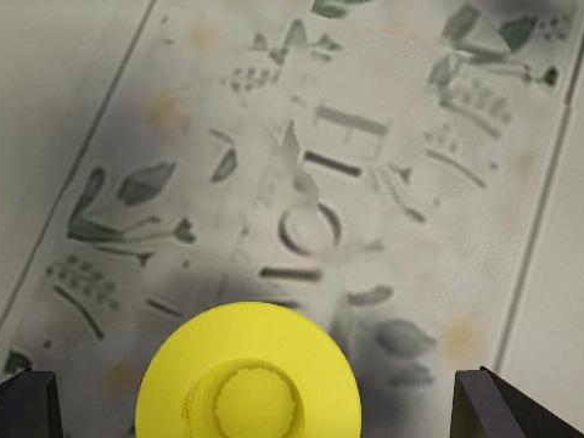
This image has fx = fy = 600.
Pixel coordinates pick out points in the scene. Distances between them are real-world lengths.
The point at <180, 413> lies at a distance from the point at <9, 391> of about 0.032m.
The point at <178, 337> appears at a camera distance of 0.113m.
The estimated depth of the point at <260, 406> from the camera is 0.128m.
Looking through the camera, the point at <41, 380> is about 0.114m away.
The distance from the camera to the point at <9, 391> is 0.110m.
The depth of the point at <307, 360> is 0.111m.
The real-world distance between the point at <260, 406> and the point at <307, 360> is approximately 0.023m.
